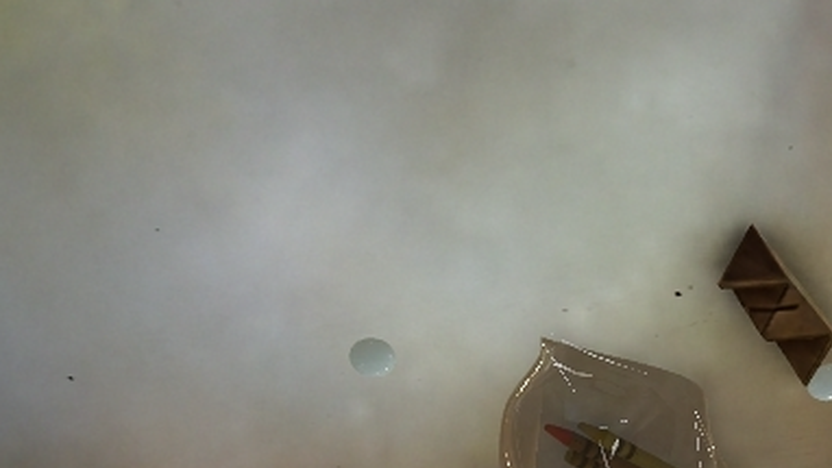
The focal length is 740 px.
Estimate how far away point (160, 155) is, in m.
0.25
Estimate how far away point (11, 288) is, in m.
0.28
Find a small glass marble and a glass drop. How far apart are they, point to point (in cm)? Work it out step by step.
Small glass marble: pixel (371, 355), depth: about 29.6 cm
Glass drop: pixel (824, 384), depth: about 30.9 cm
Gap in the image plane: about 18.8 cm
Depth gap = 30.9 - 29.6 = 1.3 cm
Total distance = sqrt(gap in the image plane^2 + depth gap^2) = sqrt(18.8^2 + 1.3^2) = 18.8 cm
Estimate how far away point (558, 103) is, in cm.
24.5
